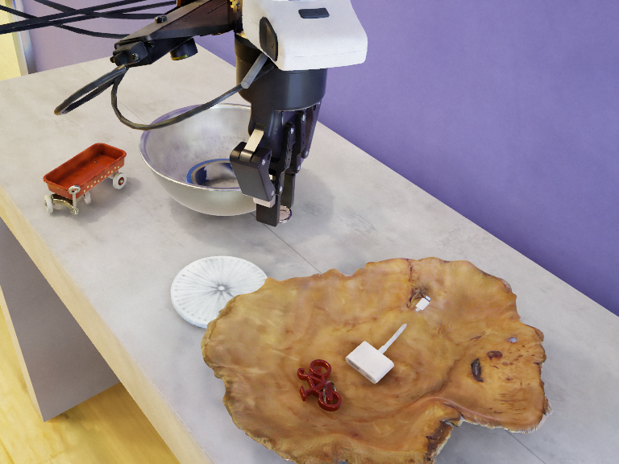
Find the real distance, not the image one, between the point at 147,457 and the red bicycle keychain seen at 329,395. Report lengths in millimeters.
~916 millimetres
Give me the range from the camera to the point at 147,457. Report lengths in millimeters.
~1321 millimetres
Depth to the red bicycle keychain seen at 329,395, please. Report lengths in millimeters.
~548 millimetres
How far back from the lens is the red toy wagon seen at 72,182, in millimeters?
~745 millimetres
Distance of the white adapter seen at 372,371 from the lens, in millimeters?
~575 millimetres
